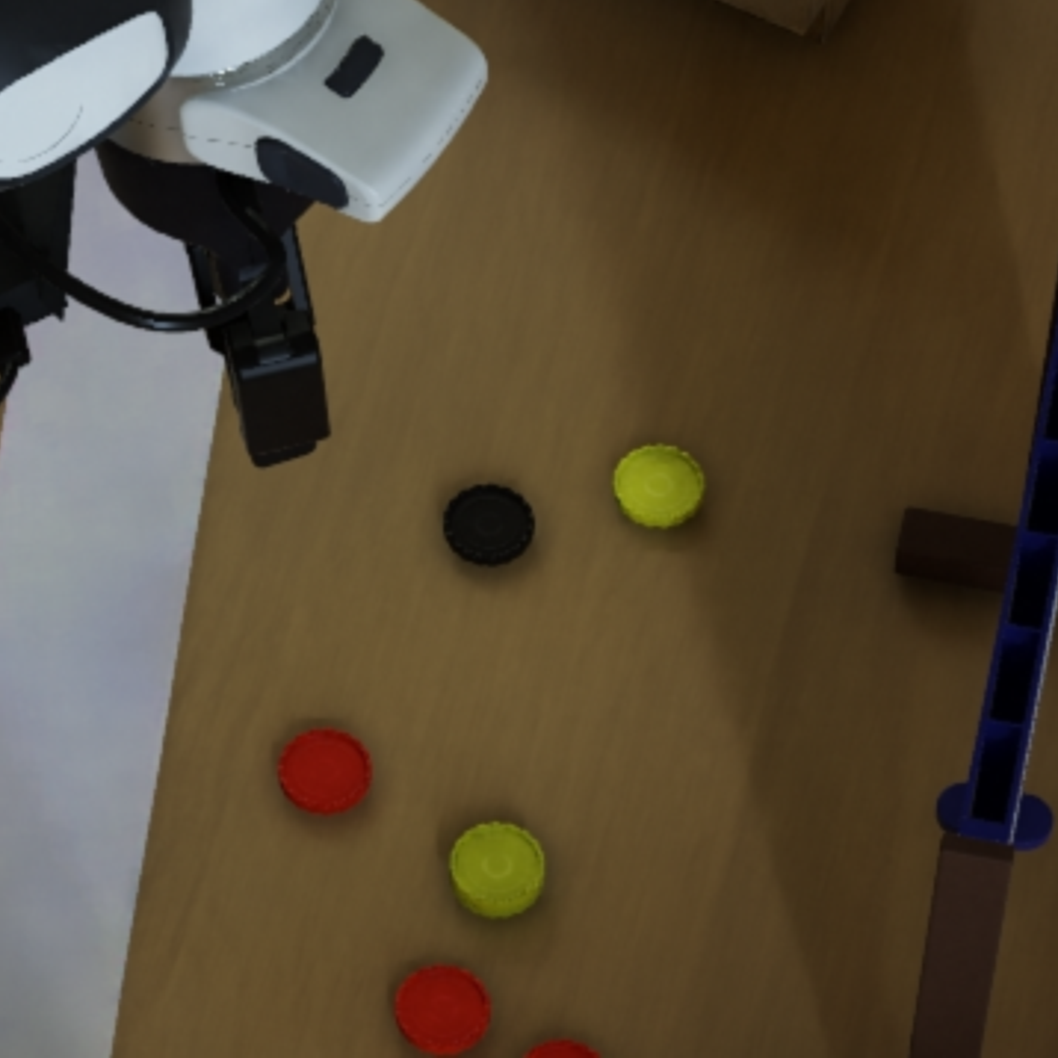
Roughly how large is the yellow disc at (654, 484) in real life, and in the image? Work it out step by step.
Actual size: about 3.1 cm
Edges: (614, 478), (702, 492)
Size in pixels = sqrt((702 - 614)^2 + (492 - 478)^2) = 89 px
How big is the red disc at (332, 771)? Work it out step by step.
Actual size: about 3.2 cm
Edges: (277, 771), (371, 771)
Size in pixels = 371 - 277 = 94 px
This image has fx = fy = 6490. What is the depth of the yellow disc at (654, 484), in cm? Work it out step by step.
Depth = focal length * actual size / size in pixels = 6490 * 3.1 / 89 = 226.1 cm
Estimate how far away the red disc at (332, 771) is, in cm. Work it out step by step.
Depth = focal length * actual size / size in pixels = 6490 * 3.2 / 94 = 220.9 cm
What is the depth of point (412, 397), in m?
2.312
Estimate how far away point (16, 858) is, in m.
2.207
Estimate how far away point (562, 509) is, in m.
2.284
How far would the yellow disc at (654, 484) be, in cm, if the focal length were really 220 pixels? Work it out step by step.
Depth = focal length * actual size / size in pixels = 220 * 3.1 / 89 = 7.7 cm
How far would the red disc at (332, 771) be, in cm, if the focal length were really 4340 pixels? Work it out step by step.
Depth = focal length * actual size / size in pixels = 4340 * 3.2 / 94 = 147.7 cm
